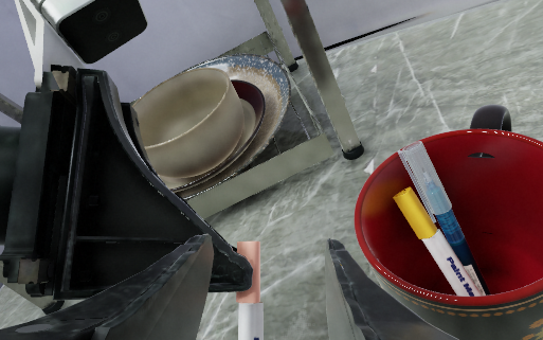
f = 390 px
The z-distance from the camera to point x=248, y=106 is 516 millimetres.
For the beige bowl at pixel x=178, y=125 versus the clear pen cap at pixel x=414, y=155, closer to the camera is the clear pen cap.
The distance separating the yellow pen cap at pixel x=416, y=209 and the beige bowl at pixel x=178, y=125 is roughly 381 millimetres.
The range from the camera to point x=517, y=168 is 207 millimetres.
With point x=44, y=41 set to zero depth, the blue rollerball pen at pixel x=445, y=218 sits at 44 millimetres.
The white pen at pixel x=447, y=263 is at a depth of 223 millimetres.
